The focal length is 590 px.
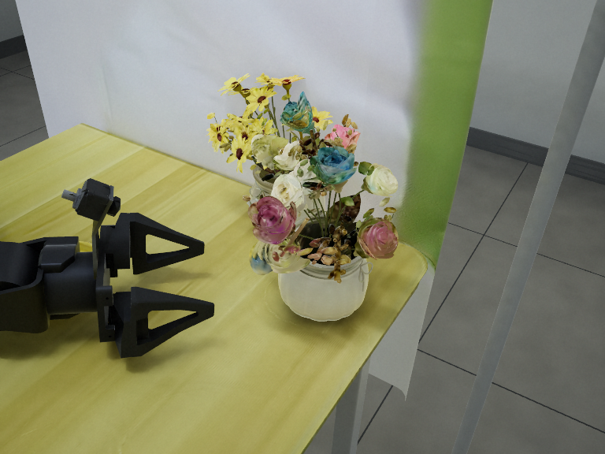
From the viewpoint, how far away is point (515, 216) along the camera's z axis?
2089 millimetres

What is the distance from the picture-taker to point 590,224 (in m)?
2.067

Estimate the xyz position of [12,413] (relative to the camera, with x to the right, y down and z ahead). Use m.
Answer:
(-0.247, 0.158, 0.504)

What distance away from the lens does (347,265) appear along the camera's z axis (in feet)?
1.841

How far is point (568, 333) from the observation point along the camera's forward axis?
1.638 m

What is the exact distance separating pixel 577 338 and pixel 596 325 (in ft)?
0.296

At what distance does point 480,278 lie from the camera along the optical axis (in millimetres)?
1810

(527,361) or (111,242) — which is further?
(527,361)

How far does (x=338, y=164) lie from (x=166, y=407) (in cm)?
25.8

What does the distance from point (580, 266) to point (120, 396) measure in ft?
5.592

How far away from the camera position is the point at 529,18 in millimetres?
2143

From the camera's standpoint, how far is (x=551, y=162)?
665 millimetres

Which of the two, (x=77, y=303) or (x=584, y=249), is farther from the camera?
(x=584, y=249)

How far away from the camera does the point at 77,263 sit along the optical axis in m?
0.534

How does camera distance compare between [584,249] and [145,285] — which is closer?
[145,285]

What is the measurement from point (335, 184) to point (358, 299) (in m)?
0.132

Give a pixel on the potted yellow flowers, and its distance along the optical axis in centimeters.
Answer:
(261, 99), 66.5 centimeters

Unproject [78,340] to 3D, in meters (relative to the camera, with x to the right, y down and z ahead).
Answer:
(-0.216, 0.110, 0.572)
